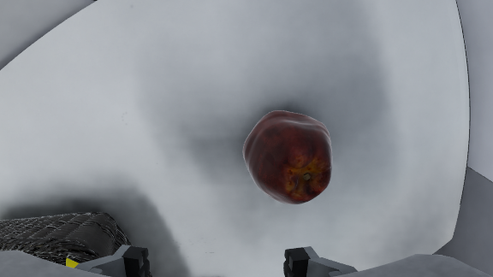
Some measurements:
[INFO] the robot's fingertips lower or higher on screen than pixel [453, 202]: lower
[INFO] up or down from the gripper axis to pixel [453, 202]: down
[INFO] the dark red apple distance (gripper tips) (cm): 9
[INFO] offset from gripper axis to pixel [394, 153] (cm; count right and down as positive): (21, -4)
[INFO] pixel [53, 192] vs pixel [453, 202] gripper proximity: pixel [53, 192]
